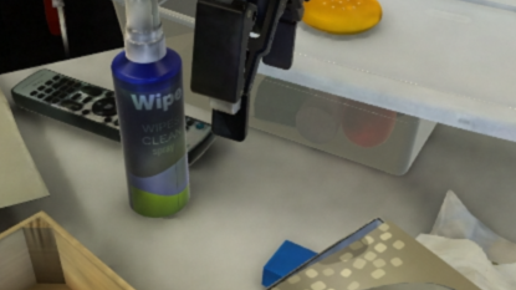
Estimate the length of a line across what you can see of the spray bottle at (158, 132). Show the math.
Real size ≈ 4.9 cm
Endpoints: (120, 135), (186, 131)
Size in pixels = √((186 − 120)² + (135 − 131)²) = 66 px
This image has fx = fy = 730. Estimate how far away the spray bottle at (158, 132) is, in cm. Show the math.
Depth = focal length × real size / size in pixels = 730 × 4.9 / 66 = 54.2 cm
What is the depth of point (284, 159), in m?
0.663
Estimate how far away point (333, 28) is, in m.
0.609
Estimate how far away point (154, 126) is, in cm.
53.9
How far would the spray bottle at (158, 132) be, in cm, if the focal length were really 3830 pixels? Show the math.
Depth = focal length × real size / size in pixels = 3830 × 4.9 / 66 = 284.3 cm
